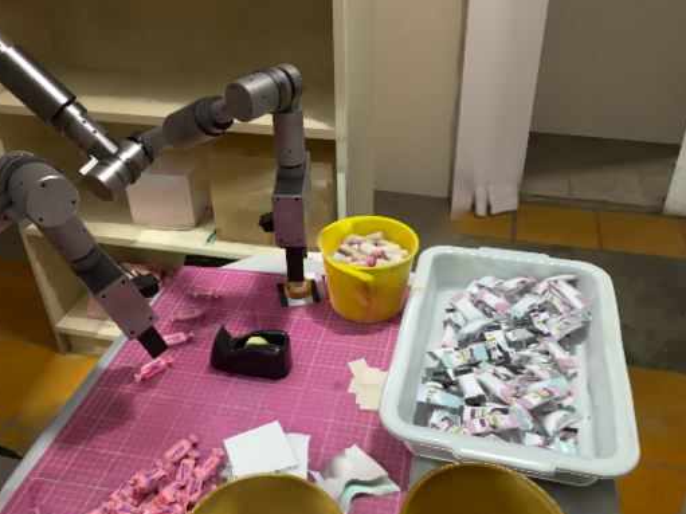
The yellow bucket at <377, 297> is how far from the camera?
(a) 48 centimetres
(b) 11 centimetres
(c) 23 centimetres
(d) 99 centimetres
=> (d)
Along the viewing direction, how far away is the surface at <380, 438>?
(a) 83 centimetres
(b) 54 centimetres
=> (a)
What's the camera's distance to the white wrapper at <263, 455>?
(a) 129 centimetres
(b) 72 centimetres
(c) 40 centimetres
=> (b)
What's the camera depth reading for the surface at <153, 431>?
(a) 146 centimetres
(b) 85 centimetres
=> (b)
